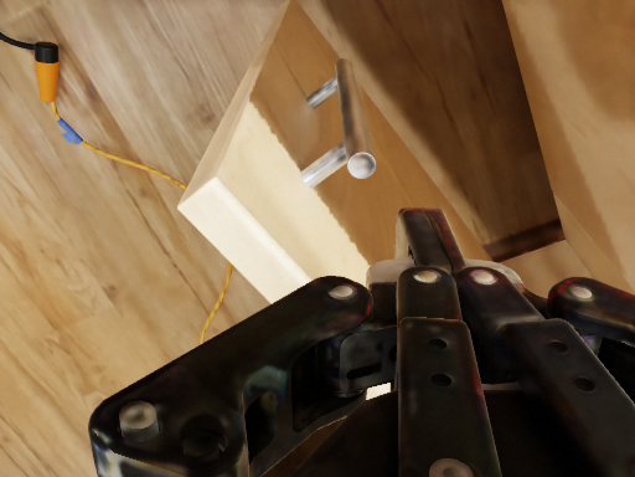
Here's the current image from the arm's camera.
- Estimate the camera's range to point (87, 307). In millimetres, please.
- 1045 mm
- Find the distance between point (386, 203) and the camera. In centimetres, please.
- 42.4 cm
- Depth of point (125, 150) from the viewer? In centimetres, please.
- 91.4 cm
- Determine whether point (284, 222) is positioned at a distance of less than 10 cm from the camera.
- nope
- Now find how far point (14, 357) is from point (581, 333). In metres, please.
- 1.164 m
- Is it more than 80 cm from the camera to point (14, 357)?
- yep
